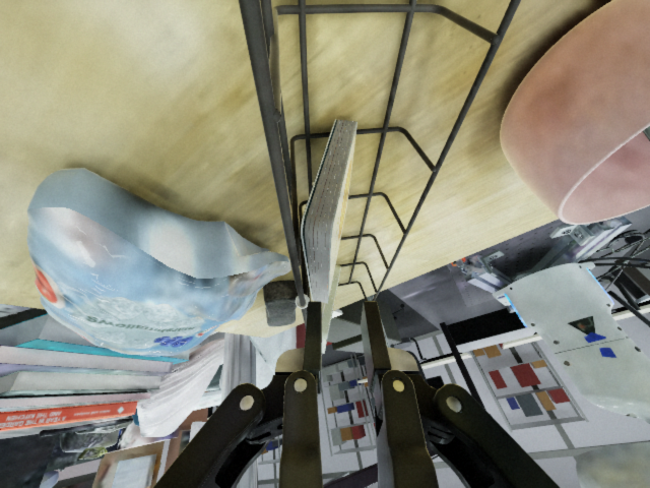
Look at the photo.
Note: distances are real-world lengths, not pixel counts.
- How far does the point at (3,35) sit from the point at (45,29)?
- Approx. 0.018 metres
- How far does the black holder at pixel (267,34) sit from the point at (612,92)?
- Approx. 0.165 metres
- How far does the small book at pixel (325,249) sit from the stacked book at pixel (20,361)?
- Approx. 0.500 metres
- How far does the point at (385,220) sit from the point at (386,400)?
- Approx. 0.216 metres
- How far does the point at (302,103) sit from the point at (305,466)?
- Approx. 0.179 metres
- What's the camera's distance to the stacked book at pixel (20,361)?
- Approx. 0.326 metres
